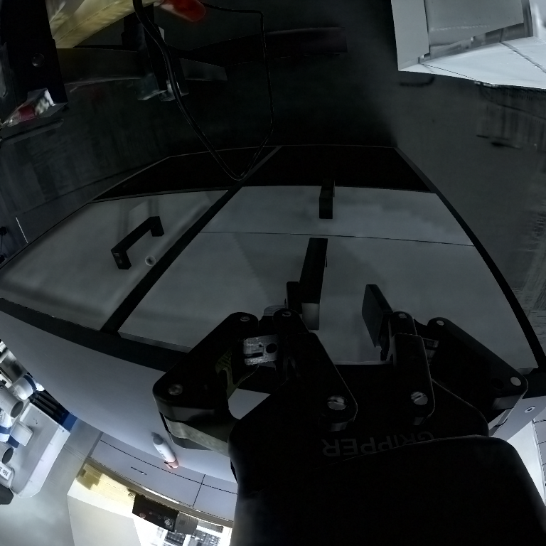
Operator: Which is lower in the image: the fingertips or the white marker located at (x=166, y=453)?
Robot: the white marker located at (x=166, y=453)
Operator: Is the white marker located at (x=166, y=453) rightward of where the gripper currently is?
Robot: no
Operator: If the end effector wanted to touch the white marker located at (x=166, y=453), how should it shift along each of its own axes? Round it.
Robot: left: 7 inches, down: 11 inches and forward: 1 inch
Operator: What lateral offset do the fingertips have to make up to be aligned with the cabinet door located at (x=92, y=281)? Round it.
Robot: left: 10 inches
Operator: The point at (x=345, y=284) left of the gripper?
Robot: no
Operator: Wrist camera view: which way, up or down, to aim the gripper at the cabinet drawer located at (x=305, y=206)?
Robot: up
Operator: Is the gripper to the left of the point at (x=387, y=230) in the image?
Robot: yes
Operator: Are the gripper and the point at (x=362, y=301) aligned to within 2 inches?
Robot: yes
